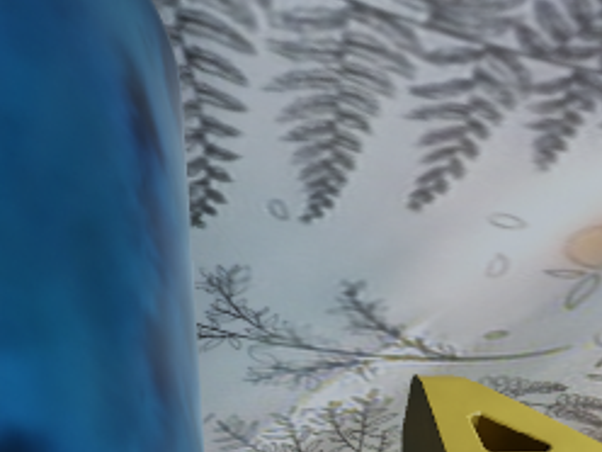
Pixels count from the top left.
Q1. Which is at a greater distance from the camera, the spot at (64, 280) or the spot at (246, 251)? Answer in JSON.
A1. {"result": "spot at (246, 251)"}

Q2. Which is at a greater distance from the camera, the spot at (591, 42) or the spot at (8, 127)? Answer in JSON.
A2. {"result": "spot at (591, 42)"}

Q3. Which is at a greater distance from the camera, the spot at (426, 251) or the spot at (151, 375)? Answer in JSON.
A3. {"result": "spot at (426, 251)"}

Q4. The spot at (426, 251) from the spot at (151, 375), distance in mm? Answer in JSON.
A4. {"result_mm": 97}

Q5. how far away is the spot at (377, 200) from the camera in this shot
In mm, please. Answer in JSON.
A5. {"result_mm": 166}

